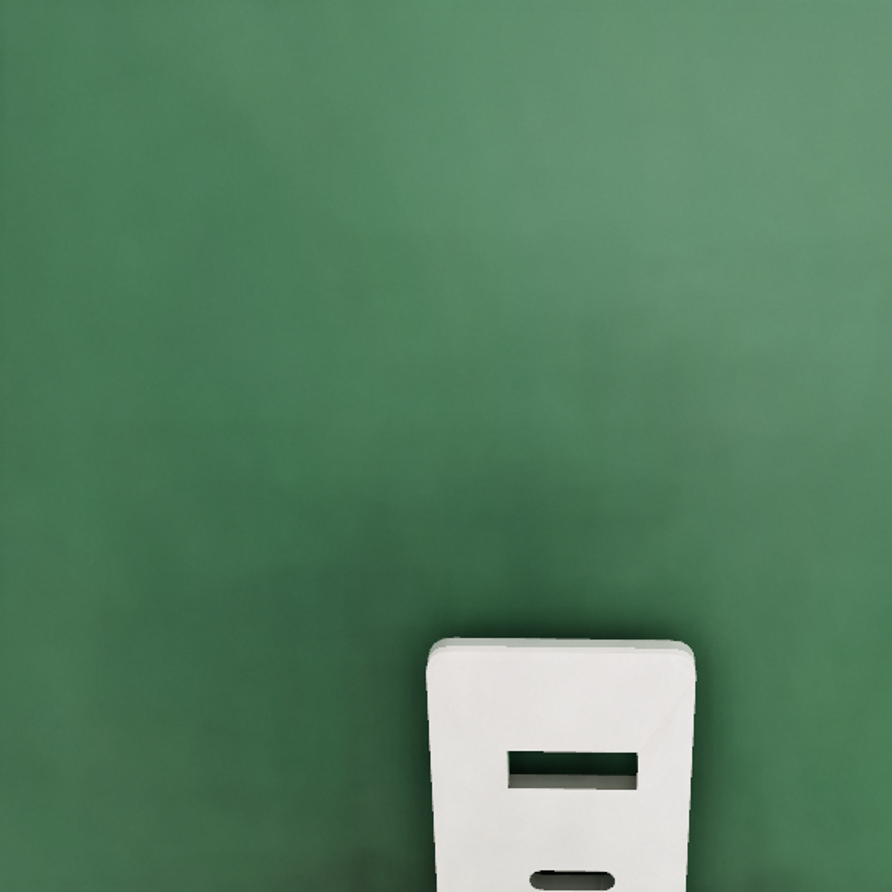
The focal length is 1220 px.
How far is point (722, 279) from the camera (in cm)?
9.5
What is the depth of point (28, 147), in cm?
9.2
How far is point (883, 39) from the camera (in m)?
0.088
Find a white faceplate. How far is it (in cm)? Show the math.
Position in the image: (569, 703)
Endpoints: (430, 765), (690, 765)
Size in pixels = 690 - 430 = 260 px
True size ≈ 2.3 cm
Depth = focal length * true size / size in pixels = 1220 * 2.3 / 260 = 10.8 cm
